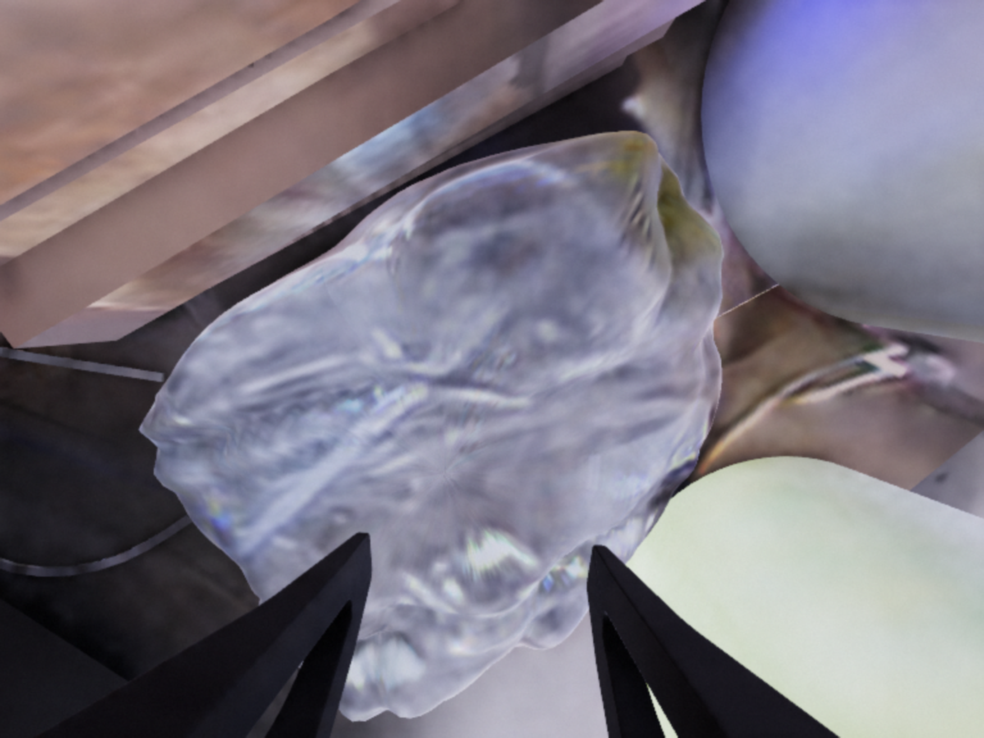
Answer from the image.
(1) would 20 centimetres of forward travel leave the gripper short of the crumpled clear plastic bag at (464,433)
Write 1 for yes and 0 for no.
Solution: 0
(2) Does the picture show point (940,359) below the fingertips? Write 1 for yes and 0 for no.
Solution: 0
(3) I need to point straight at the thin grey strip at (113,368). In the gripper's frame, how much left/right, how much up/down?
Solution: Left 244 millimetres / down 14 millimetres
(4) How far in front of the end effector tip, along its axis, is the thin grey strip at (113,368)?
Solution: 169 millimetres
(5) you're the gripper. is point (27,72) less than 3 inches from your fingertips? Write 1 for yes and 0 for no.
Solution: 0
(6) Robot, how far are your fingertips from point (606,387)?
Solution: 107 millimetres
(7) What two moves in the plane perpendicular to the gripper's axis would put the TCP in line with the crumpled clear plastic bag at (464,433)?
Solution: Left 12 millimetres / down 17 millimetres
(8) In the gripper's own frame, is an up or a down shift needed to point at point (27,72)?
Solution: Up
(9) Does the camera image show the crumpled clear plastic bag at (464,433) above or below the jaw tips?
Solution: Above
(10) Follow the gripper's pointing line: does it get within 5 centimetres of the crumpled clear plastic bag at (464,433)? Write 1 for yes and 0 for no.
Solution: 1
